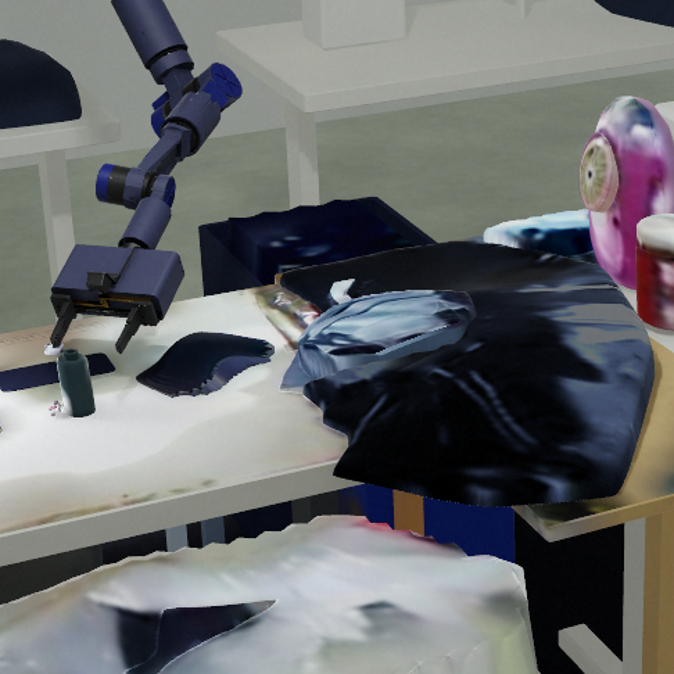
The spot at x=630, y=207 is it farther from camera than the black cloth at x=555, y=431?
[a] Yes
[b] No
a
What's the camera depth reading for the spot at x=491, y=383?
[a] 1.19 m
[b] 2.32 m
b
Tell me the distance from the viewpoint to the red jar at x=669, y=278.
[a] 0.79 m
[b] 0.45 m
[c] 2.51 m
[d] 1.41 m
c
